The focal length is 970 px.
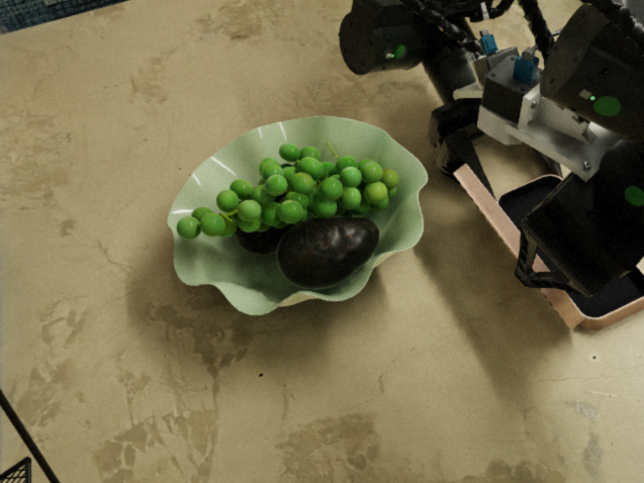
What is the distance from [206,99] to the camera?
3.498ft

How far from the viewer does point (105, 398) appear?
0.827 m

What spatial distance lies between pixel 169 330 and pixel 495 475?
0.318 m

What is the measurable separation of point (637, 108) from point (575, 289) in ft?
0.495

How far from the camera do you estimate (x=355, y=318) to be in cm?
82.9

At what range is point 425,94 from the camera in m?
1.004

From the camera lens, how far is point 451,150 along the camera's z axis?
862 mm

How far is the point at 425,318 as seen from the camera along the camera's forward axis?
0.814 meters

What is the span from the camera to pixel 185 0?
3.947 feet

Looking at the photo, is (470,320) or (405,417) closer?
(405,417)

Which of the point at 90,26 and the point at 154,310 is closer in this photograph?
the point at 154,310

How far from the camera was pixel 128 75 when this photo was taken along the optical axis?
1122mm

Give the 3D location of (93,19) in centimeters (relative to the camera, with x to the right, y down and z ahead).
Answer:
(-27.8, -27.1, 121.1)

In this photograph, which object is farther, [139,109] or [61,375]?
[139,109]

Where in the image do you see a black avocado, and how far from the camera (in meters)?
(311, 263), 0.810 meters

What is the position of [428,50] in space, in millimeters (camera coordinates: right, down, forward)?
(99, -179, 902)

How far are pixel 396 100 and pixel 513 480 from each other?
17.63 inches

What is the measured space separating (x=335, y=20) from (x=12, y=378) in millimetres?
534
